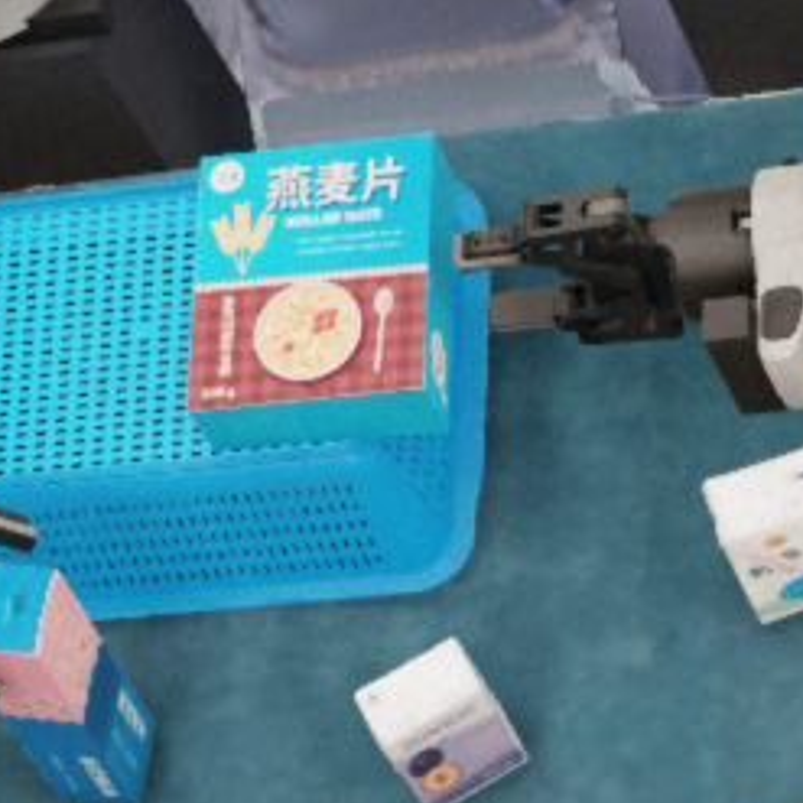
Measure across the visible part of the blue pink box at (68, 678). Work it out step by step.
Physical size ≈ 7.1 cm
Edge pixels: (3, 719), (110, 652)
Size in pixels = √((110 − 3)² + (719 − 652)²) = 126 px
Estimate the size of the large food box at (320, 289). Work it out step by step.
Physical size ≈ 17.2 cm
Edge pixels: (320, 143), (320, 442)
Size in pixels = 442 − 143 = 299 px
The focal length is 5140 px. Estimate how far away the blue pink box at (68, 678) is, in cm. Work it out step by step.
Depth = focal length × physical size / size in pixels = 5140 × 7.1 / 126 = 289.6 cm
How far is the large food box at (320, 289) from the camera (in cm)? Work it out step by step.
Depth = focal length × physical size / size in pixels = 5140 × 17.2 / 299 = 295.7 cm
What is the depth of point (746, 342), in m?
2.769
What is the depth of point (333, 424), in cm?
287.9
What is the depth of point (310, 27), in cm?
326.6
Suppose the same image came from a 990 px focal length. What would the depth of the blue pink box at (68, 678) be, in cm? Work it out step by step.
Depth = focal length × physical size / size in pixels = 990 × 7.1 / 126 = 55.8 cm
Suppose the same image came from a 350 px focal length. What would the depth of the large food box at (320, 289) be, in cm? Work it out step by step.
Depth = focal length × physical size / size in pixels = 350 × 17.2 / 299 = 20.1 cm
